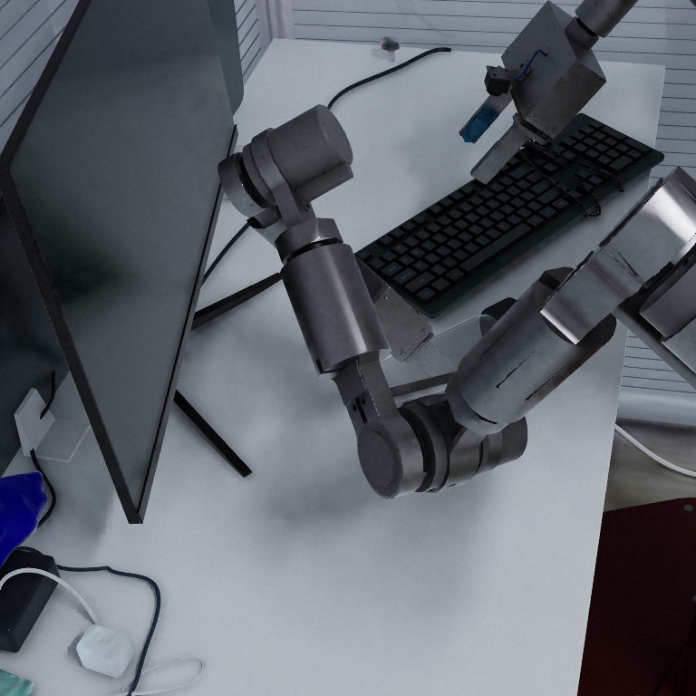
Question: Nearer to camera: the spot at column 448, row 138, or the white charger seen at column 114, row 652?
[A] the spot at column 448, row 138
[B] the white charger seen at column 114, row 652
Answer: B

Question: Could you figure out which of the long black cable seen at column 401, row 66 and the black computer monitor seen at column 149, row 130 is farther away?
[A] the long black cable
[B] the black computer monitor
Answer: A

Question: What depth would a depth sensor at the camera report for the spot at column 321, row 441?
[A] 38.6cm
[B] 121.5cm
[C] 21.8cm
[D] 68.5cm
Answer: B

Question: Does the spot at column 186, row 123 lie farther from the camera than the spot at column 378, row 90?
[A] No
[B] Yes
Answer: A

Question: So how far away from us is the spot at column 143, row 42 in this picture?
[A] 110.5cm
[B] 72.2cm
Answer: A

